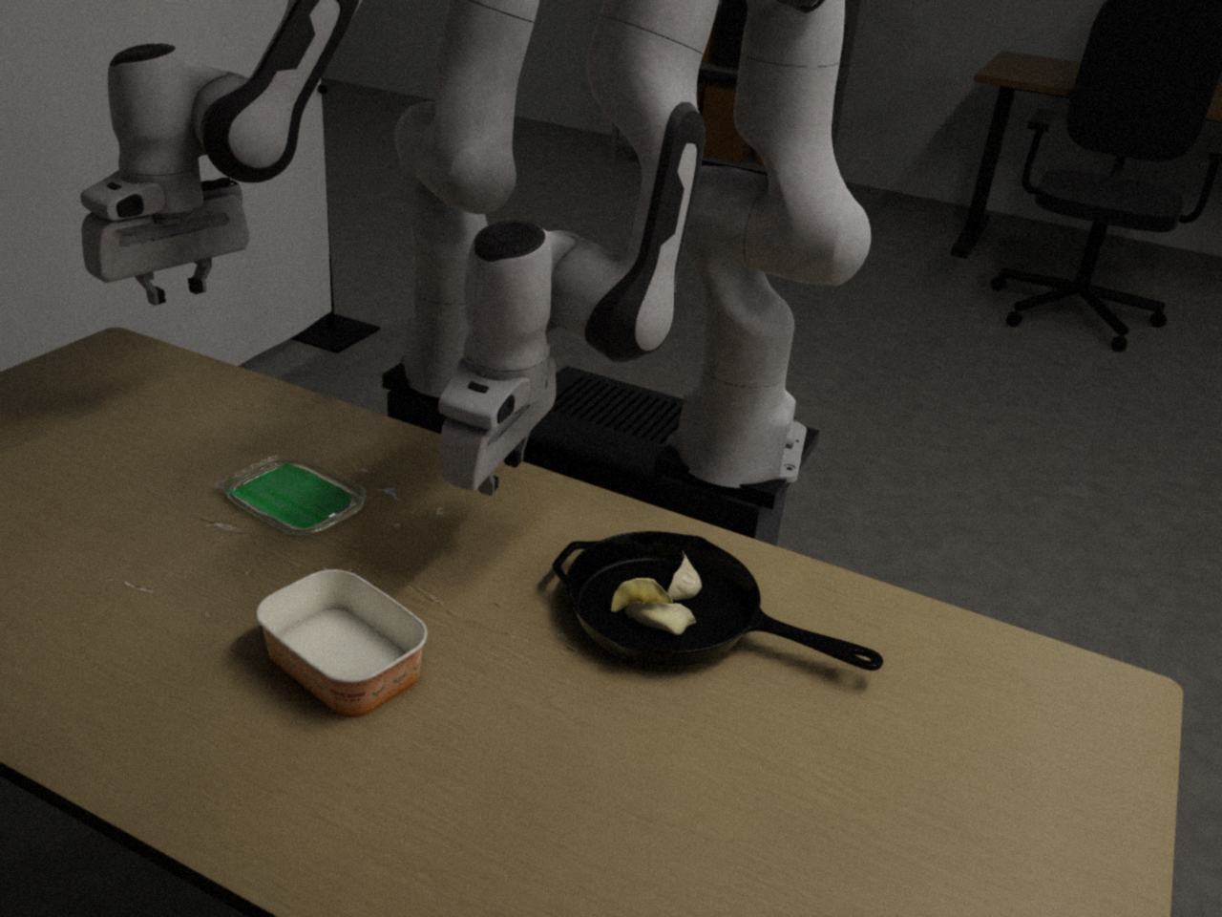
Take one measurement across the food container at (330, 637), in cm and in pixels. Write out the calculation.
Physical size ~ 12.1 cm
Edge pixels: (302, 685), (380, 590)
Size in pixels = sqrt((380 - 302)**2 + (685 - 590)**2) = 123 px
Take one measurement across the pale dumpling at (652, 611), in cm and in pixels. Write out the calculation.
Physical size ~ 7.1 cm
Edge pixels: (630, 605), (692, 623)
Size in pixels = sqrt((692 - 630)**2 + (623 - 605)**2) = 65 px
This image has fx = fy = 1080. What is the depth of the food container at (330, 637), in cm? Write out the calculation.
Distance = focal length * physical size / size in pixels = 1080 * 12.1 / 123 = 106.2 cm
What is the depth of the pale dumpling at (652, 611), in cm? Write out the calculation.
Distance = focal length * physical size / size in pixels = 1080 * 7.1 / 65 = 118.0 cm
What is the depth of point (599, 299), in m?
1.072
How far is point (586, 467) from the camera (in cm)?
167.6
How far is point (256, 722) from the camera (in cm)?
101.6
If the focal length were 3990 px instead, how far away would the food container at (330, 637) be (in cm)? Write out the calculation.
Distance = focal length * physical size / size in pixels = 3990 * 12.1 / 123 = 392.5 cm
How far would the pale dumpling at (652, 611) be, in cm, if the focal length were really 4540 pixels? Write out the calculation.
Distance = focal length * physical size / size in pixels = 4540 * 7.1 / 65 = 495.9 cm
